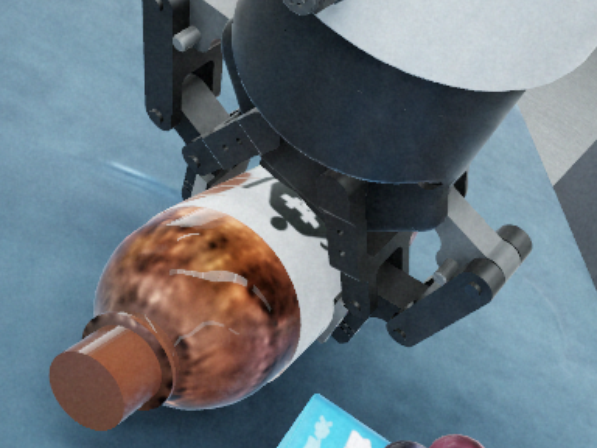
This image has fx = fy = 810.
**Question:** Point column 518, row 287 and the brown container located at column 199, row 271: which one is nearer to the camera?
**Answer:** brown container located at column 199, row 271

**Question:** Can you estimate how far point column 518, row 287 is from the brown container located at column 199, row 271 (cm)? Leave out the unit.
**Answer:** 27.6

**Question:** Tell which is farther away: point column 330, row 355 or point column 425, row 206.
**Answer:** point column 330, row 355

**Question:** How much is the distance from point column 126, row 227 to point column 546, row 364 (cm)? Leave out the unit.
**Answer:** 23.3

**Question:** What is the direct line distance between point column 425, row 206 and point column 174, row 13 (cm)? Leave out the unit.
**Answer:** 9.3

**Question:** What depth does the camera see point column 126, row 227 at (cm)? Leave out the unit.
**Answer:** 33.6

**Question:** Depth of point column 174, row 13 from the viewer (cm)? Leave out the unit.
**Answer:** 25.0

